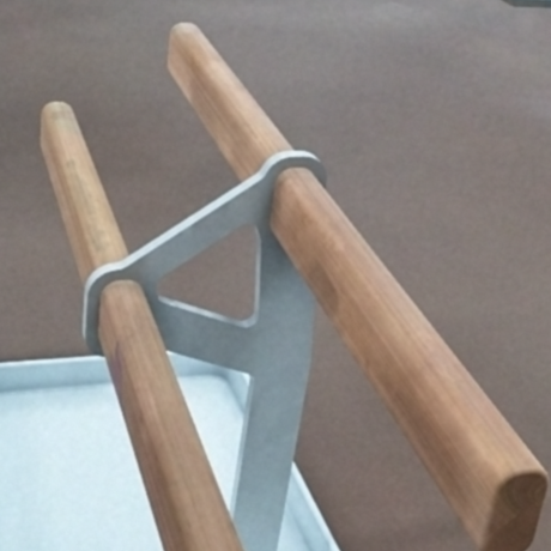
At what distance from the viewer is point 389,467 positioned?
0.41m

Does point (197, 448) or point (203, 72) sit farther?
point (203, 72)

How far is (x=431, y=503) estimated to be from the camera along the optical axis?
0.40 m

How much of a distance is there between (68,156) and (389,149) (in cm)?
38.0

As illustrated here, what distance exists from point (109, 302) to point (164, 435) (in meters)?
0.06

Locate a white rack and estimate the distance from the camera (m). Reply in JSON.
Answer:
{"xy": [187, 497], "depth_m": 0.211}

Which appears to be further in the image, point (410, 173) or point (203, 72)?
point (410, 173)

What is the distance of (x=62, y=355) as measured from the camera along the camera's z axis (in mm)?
454

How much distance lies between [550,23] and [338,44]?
0.26m

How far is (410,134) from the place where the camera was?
72.4 cm

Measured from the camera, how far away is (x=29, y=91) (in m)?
0.71

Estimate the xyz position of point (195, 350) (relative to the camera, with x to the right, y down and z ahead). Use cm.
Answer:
(-2.0, 1.9, 29.6)

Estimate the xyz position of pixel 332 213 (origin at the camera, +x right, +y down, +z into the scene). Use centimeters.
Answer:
(1.3, -1.4, 25.8)

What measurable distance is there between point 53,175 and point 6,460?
10.0 cm

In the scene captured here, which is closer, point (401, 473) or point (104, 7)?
point (401, 473)

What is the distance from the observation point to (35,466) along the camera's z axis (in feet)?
1.27

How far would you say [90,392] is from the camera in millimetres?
428

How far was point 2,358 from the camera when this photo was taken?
447 millimetres
